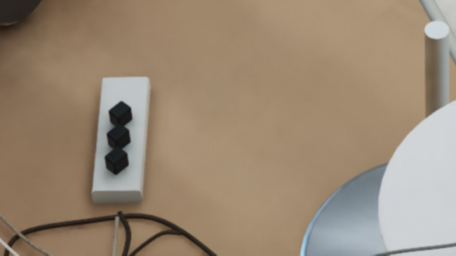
width of the power strip? Tell me briefly. -> Around 8 centimeters, I'd say.
